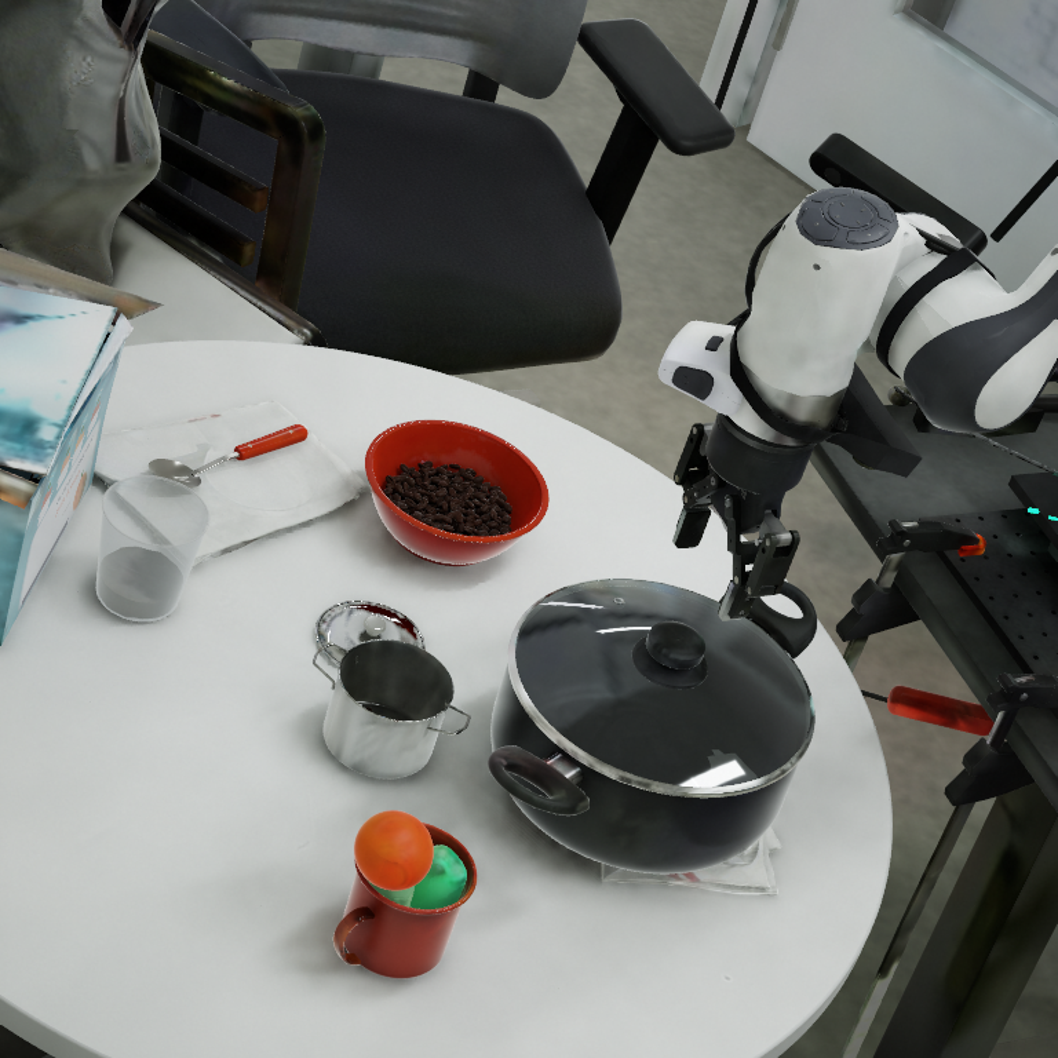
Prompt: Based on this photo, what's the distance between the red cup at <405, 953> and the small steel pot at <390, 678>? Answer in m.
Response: 0.30 metres

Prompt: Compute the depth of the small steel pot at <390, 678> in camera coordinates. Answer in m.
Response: 2.46 metres

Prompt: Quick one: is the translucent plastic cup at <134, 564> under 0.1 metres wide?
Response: yes

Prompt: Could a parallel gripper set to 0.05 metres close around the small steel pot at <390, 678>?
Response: no

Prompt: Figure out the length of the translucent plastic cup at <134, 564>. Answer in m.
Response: 0.12 metres

